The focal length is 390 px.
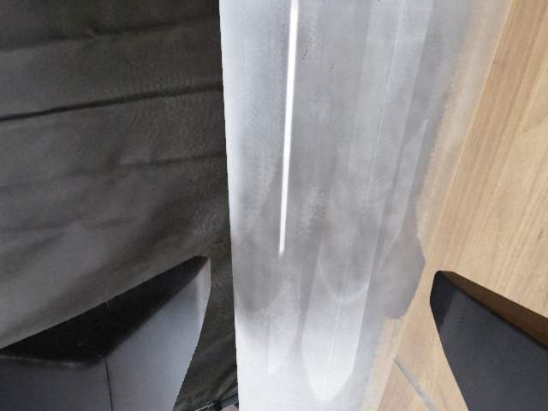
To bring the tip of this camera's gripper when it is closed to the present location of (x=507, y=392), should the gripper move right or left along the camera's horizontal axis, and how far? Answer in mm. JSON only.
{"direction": "right", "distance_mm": 31}

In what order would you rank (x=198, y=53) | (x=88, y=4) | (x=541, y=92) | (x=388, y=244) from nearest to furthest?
(x=388, y=244), (x=541, y=92), (x=88, y=4), (x=198, y=53)

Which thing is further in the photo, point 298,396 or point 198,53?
point 198,53

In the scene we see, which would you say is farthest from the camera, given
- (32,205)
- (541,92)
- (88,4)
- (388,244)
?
(32,205)

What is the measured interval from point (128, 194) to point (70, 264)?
0.156m

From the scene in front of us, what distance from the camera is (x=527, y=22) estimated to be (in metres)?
0.345

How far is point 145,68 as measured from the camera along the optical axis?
545 millimetres

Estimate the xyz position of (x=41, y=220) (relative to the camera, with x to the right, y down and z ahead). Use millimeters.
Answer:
(-362, 23, 613)

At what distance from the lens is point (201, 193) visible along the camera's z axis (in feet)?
2.246

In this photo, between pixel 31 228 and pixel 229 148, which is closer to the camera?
pixel 229 148

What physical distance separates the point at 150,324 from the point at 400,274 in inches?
1.79

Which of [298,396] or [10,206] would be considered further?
[10,206]

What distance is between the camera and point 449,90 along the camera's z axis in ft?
0.169

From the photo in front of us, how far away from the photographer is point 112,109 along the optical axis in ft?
1.837

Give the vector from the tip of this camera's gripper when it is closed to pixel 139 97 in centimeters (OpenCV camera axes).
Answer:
(-20.5, -17.6, 45.7)

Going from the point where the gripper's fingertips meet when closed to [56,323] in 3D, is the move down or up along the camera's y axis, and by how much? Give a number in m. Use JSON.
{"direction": "down", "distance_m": 0.189}

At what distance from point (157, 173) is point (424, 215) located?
24.33 inches

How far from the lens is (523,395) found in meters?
0.069

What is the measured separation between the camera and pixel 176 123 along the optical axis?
604 mm

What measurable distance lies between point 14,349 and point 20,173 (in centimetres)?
61.4

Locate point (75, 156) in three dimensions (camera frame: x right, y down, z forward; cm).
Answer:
(-29.5, -7.3, 58.5)

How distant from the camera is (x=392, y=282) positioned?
0.071 meters

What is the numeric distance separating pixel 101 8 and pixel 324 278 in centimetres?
55.0

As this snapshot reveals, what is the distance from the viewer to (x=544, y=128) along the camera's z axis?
1.148 feet

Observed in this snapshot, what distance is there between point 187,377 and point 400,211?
978 millimetres

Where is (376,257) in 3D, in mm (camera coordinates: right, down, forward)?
(17, 9, 66)

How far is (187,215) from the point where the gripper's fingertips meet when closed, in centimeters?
61.1
